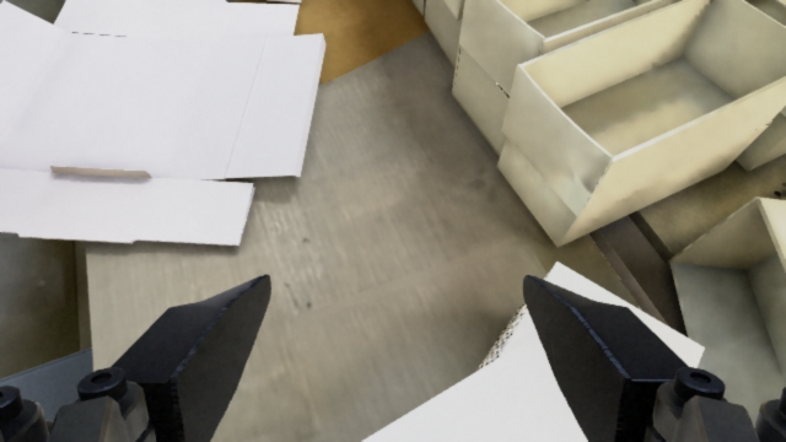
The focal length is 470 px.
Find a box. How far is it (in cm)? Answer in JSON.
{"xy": [700, 50], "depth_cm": 32.0}
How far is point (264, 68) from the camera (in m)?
0.393
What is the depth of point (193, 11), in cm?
43.9
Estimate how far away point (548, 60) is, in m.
0.266
